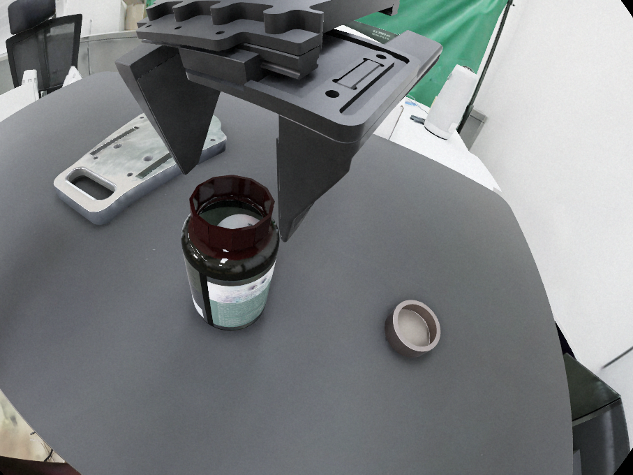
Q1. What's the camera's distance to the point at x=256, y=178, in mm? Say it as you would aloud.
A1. Three hundred forty-seven millimetres.

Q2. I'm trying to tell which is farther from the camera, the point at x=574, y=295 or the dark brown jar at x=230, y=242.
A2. The point at x=574, y=295.

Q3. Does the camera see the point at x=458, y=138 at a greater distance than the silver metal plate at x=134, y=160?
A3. Yes.

